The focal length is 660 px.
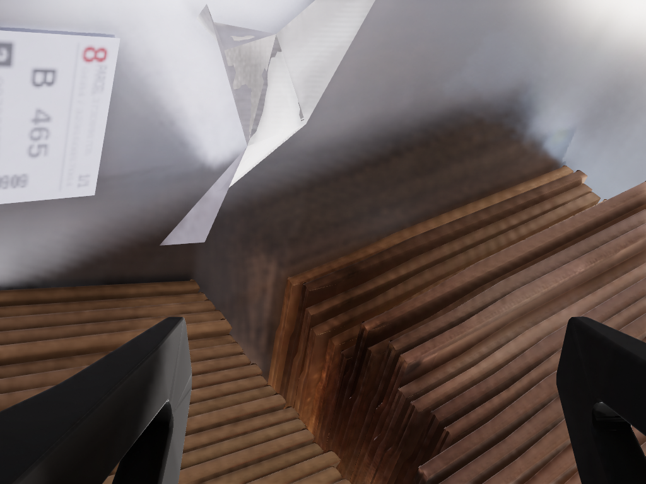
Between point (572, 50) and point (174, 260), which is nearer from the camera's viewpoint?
point (174, 260)

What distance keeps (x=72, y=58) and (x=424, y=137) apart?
240mm

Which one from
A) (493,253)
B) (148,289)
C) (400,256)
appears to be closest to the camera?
(148,289)

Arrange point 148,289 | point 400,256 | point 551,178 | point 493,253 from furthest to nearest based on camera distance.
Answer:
point 551,178 > point 493,253 > point 400,256 > point 148,289

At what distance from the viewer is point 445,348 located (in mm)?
375

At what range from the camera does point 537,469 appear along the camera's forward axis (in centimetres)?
33.8

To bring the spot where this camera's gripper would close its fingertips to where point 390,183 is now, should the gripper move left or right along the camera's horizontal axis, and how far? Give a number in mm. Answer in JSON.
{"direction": "right", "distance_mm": 36}

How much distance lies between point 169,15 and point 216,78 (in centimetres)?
4.0

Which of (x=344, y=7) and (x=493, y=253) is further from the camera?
(x=493, y=253)

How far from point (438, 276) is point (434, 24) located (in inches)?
7.14

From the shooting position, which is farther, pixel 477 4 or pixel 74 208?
pixel 477 4

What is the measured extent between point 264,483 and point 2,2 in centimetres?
21.0

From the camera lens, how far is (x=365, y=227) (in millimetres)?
457

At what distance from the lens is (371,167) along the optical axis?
0.415 meters

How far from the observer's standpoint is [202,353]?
0.337 meters

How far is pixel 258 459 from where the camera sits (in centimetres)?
29.1

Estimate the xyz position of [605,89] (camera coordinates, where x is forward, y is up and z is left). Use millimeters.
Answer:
(536, 124, -230)

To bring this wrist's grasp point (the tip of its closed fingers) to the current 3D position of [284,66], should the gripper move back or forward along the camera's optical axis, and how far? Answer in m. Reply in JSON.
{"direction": "forward", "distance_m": 0.185}

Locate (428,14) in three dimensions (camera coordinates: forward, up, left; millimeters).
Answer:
(356, 123, -57)

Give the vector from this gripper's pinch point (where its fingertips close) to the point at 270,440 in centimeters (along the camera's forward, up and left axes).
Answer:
(19.4, -7.4, 3.3)

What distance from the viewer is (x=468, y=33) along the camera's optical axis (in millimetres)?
386

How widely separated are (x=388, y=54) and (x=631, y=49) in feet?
0.876

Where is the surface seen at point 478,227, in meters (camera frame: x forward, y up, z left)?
(0.509, 0.011, -0.121)

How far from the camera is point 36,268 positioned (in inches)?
12.20

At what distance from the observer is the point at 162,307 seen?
0.349 m

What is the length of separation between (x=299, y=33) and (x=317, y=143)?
0.087m

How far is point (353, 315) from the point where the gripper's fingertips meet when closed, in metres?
0.322
